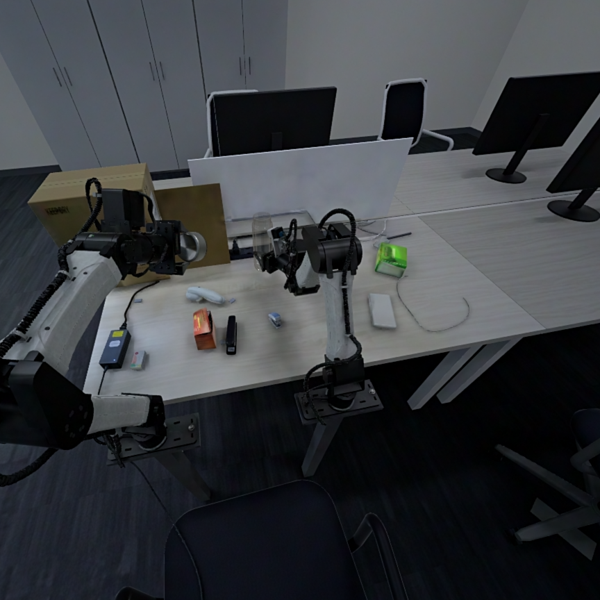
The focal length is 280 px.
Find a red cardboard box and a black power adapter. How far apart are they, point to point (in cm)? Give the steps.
Red cardboard box: at (201, 323), depth ~ 81.0 cm
Black power adapter: at (112, 346), depth ~ 82.2 cm
Difference across the image ~ 27.2 cm
Depth difference = 82.2 - 81.0 = 1.2 cm
Distance = sqrt(difference across the image**2 + depth difference**2) = sqrt(27.2**2 + 1.2**2) = 27.2 cm
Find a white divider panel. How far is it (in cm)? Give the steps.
Location: (374, 172)
Opposite edges: (300, 148), (306, 209)
Size in pixels = sqrt((306 - 300)**2 + (209 - 148)**2) = 61 px
Physical size ~ 21.4 cm
Depth = focal length * physical size / size in pixels = 280 * 21.4 / 61 = 98.2 cm
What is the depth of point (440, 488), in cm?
121.4
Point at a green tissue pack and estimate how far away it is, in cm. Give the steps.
Location: (389, 253)
Opposite edges: (376, 256), (406, 263)
Size in pixels = sqrt((406 - 376)**2 + (263 - 256)**2) = 31 px
Physical size ~ 11.2 cm
Depth = focal length * physical size / size in pixels = 280 * 11.2 / 31 = 101.2 cm
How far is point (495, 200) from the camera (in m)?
1.427
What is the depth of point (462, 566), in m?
1.046
